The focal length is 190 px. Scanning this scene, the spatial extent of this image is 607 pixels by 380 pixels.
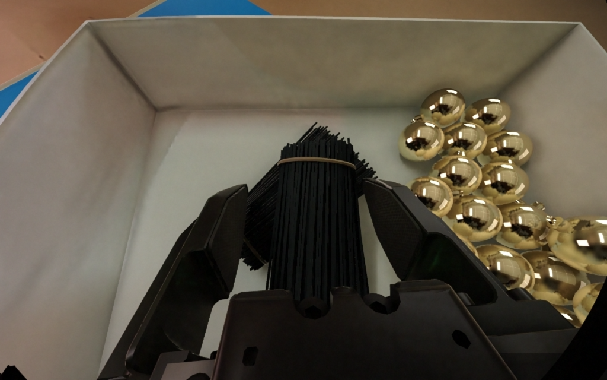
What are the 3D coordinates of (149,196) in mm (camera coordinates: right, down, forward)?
(-114, 5, 144)

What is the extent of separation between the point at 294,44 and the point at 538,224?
0.191 meters

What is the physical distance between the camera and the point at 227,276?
0.228 feet

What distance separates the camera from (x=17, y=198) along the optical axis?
0.095 meters

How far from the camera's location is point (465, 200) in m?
0.127

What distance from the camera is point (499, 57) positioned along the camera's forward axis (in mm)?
142

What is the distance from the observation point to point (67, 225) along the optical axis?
10.8cm

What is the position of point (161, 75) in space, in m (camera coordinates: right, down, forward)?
(-0.107, -0.086, 0.145)

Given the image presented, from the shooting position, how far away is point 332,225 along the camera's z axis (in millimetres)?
91

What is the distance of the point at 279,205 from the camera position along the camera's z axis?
97 millimetres

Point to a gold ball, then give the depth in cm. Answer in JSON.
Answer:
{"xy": [448, 172], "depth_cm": 13.3}

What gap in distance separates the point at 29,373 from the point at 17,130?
116mm

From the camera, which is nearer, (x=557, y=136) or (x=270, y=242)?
(x=270, y=242)

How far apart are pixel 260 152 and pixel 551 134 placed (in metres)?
0.211

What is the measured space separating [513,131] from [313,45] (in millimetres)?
158

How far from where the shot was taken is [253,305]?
28mm

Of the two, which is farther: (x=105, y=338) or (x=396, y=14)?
(x=396, y=14)

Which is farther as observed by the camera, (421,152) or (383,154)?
(383,154)
